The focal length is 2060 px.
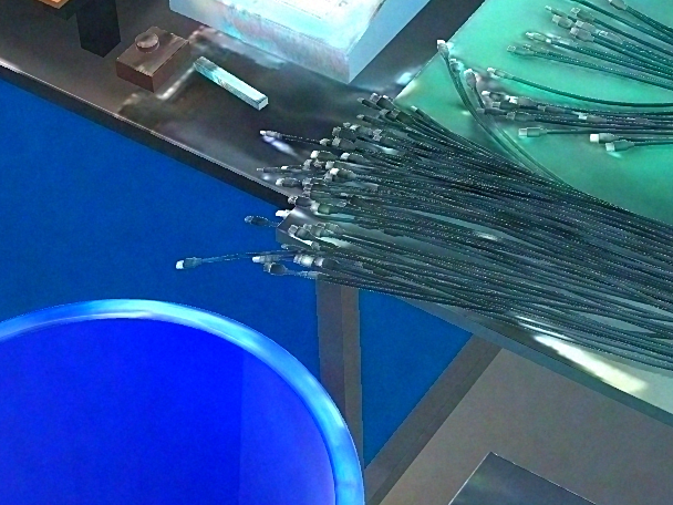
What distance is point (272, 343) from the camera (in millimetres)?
2084

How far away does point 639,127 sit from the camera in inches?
78.75

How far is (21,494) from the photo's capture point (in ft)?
7.368

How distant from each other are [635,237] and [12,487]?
30.74 inches

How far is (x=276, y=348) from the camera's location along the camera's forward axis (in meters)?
2.079

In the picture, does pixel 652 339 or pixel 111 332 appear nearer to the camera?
pixel 652 339

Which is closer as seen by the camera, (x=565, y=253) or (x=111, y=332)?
(x=565, y=253)

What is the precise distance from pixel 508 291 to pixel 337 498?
0.881 ft

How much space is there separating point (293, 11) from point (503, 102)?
24.7 cm

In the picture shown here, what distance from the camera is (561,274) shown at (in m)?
1.845

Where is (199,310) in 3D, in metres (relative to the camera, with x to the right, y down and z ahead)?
(-0.141, 0.060, 2.117)

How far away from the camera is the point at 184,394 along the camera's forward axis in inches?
85.57

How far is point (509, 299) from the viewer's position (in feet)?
6.032

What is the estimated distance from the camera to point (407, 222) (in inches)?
75.03

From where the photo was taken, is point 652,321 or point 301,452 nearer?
point 652,321

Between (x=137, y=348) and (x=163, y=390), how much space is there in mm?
62

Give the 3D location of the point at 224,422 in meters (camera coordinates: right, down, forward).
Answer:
(-0.119, 0.180, 2.172)

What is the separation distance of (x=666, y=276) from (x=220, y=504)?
654 millimetres

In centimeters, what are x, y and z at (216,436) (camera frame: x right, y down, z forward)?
(-12.8, 19.7, 219.3)

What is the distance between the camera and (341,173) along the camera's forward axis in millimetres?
1954

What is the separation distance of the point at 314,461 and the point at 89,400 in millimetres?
288
